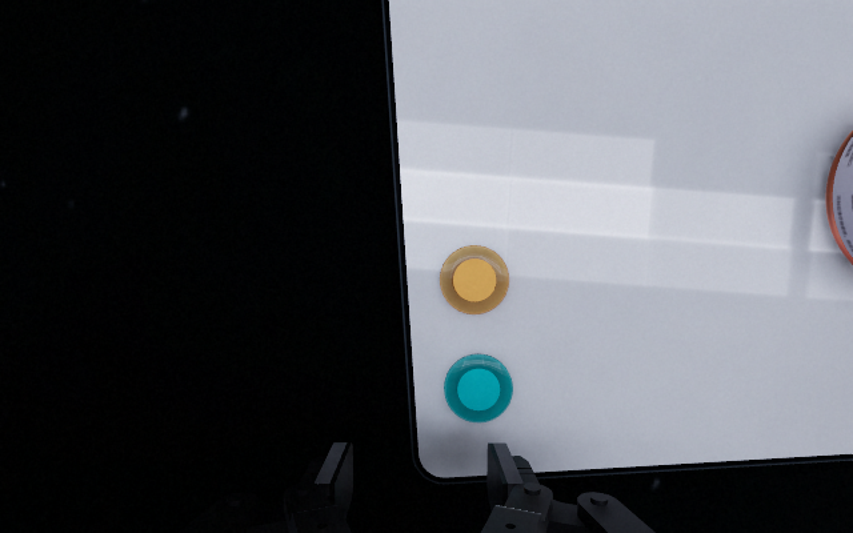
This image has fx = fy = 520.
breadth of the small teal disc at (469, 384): 3.0 cm.
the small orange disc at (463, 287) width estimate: 2.9 cm.
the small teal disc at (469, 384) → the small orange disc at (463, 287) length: 4.2 cm.
